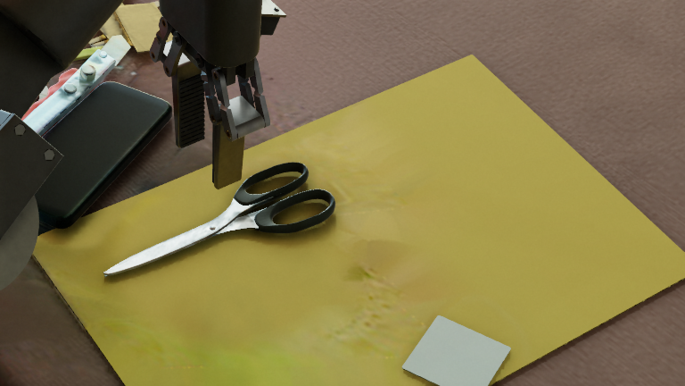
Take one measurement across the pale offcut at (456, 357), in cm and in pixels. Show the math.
Physical span ≈ 6.0 cm
Endpoints: (419, 341), (494, 375)
Span in the image = sqrt((494 - 419)^2 + (375 - 341)^2) = 82 px
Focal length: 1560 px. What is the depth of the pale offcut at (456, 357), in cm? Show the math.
Distance from the camera = focal length * physical span / span in the image = 1560 * 6.0 / 82 = 114.1 cm
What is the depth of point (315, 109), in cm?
132.3
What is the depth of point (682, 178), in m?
1.29
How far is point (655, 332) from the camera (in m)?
1.17
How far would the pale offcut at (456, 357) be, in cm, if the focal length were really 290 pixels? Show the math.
Distance from the camera = focal length * physical span / span in the image = 290 * 6.0 / 82 = 21.2 cm
